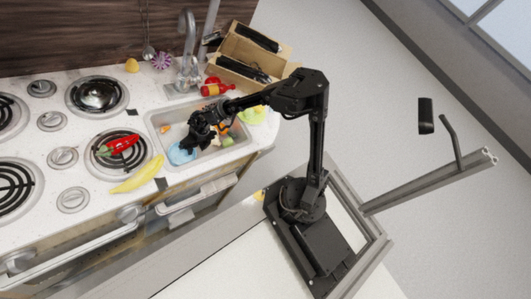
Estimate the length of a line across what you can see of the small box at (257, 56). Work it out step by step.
Actual span ≈ 27.3 cm
Opposite edges: (207, 35), (285, 69)
Span in pixels = √((285 − 207)² + (69 − 35)²) = 85 px
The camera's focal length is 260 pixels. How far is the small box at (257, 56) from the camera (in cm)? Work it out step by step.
Depth = focal length × actual span / span in pixels = 260 × 27.3 / 85 = 83.5 cm
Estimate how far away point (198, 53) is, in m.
0.84
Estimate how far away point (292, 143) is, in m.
1.54
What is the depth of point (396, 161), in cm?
181.3
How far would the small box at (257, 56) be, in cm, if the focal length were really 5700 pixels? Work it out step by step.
Depth = focal length × actual span / span in pixels = 5700 × 27.3 / 85 = 1830.7 cm
